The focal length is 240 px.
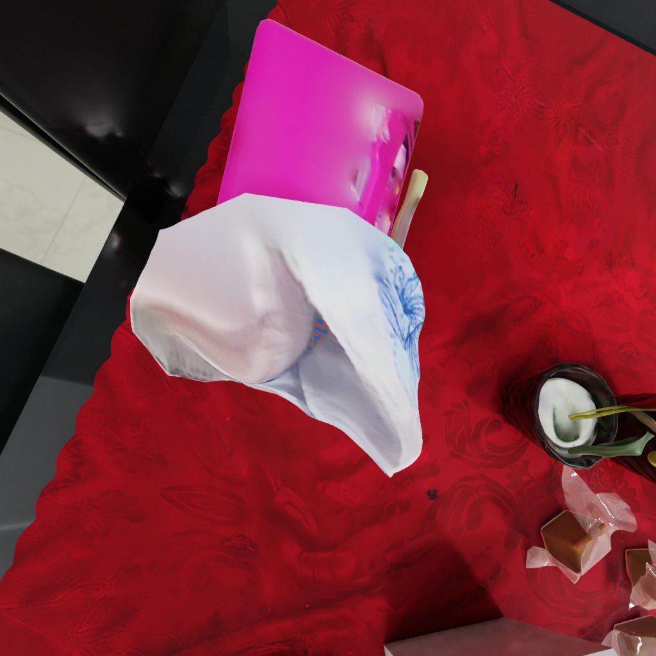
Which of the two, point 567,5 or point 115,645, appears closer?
point 115,645

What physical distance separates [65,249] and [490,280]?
1488mm

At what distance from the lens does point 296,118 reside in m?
0.217

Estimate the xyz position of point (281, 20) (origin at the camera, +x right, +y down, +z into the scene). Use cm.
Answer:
(-7.1, -46.8, 37.0)

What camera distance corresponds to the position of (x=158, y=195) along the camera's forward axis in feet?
1.053

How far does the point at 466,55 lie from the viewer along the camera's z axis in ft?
1.343

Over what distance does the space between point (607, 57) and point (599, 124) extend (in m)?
0.148

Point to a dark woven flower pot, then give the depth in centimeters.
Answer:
[579,401], 30.4 centimeters

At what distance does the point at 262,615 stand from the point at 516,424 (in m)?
0.391

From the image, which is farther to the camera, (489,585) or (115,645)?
(489,585)

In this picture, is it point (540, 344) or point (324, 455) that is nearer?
point (324, 455)

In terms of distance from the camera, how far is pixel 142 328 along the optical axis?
6.22 inches

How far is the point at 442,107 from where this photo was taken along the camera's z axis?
392mm

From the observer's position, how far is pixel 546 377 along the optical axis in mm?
285

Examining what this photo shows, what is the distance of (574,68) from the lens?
1.438 feet

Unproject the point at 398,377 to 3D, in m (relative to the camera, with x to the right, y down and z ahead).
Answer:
(0.047, 0.034, 0.164)

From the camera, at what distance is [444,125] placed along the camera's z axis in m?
0.389

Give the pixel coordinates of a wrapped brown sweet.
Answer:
[589, 542]

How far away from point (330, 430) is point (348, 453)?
0.037 metres
